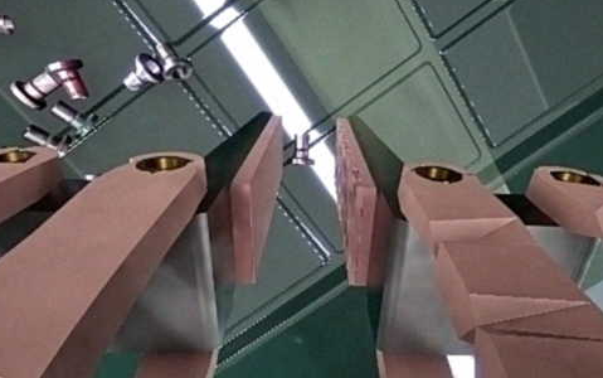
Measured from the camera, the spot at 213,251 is 45 millimetres away.
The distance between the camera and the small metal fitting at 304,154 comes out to 113 millimetres.
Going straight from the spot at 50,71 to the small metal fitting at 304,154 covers 76 millimetres.
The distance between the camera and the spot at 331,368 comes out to 151 millimetres.
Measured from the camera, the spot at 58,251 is 26 millimetres away.
